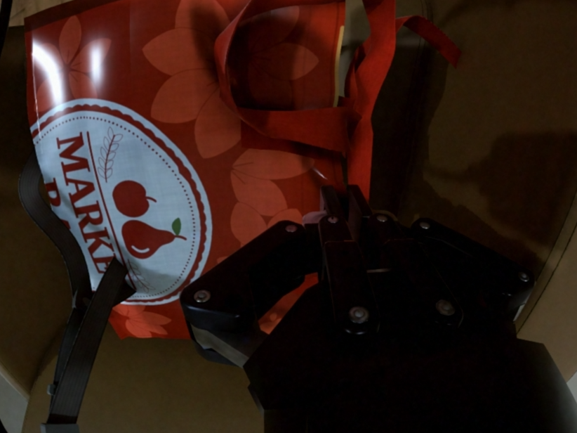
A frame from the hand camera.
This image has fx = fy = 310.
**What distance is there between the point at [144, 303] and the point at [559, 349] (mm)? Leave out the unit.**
291

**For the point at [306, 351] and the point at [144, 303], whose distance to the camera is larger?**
point at [144, 303]

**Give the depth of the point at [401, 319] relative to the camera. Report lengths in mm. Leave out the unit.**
80

